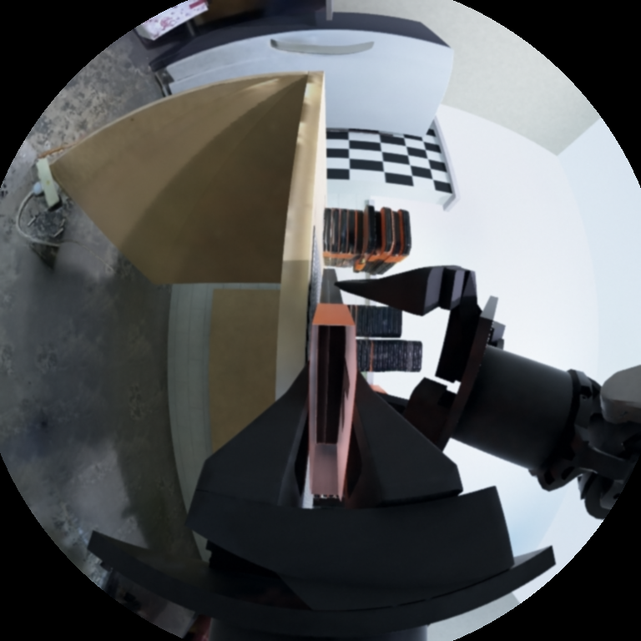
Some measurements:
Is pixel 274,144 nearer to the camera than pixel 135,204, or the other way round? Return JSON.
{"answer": "pixel 274,144"}
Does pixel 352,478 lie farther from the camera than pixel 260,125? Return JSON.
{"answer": false}
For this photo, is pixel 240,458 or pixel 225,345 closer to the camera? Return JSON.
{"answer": "pixel 240,458"}
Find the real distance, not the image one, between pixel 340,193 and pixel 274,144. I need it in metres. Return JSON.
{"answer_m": 0.756}
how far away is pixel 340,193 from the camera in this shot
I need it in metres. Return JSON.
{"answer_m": 0.993}
